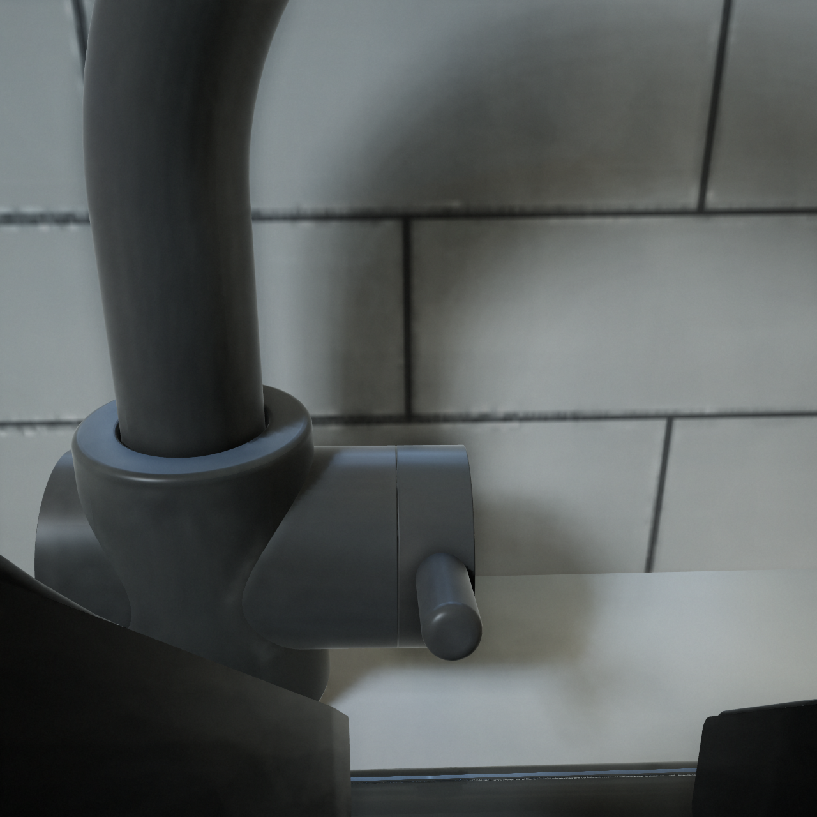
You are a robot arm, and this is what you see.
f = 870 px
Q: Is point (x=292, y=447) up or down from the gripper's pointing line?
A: up
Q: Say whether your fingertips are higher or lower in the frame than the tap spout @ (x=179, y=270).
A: lower
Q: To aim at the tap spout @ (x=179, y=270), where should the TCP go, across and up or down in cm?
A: left: 3.9, up: 3.7
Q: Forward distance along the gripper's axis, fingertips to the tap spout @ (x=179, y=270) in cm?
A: 4.2
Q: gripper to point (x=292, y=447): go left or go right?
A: left
